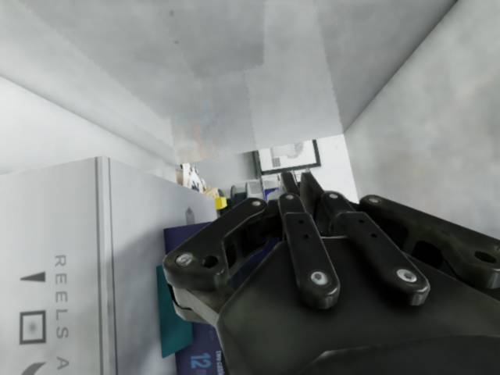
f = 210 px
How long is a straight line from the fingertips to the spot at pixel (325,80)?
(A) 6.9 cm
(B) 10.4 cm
(B) 10.4 cm
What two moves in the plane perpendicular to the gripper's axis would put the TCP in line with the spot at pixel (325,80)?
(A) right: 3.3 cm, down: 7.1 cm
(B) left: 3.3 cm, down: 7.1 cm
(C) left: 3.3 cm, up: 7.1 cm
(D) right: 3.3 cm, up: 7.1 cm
(D) right: 3.3 cm, up: 7.1 cm
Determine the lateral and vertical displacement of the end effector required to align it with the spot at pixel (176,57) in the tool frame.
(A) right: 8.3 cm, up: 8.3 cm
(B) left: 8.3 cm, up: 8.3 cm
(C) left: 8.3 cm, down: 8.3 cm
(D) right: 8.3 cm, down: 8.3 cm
(B) left: 8.3 cm, up: 8.3 cm
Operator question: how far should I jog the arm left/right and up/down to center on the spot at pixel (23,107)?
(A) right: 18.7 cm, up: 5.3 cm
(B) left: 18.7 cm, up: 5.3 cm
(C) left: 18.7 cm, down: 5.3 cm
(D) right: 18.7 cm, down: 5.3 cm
(B) left: 18.7 cm, up: 5.3 cm
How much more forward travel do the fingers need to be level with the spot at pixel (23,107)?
0.7 cm.
